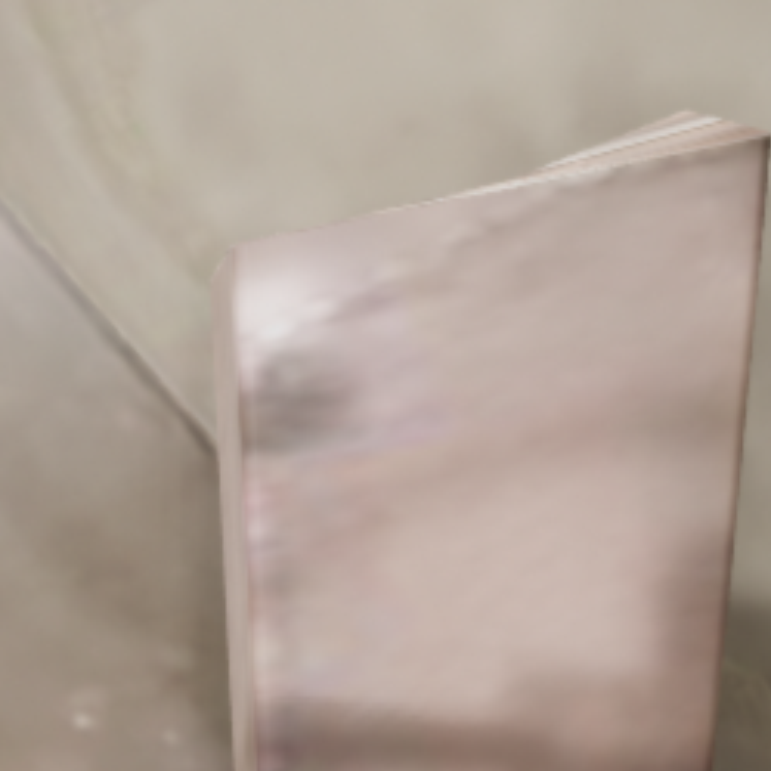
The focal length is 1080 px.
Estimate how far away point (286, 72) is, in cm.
18.6
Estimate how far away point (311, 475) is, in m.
0.126
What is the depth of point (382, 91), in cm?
18.7
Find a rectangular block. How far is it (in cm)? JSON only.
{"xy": [543, 531], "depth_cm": 12.8}
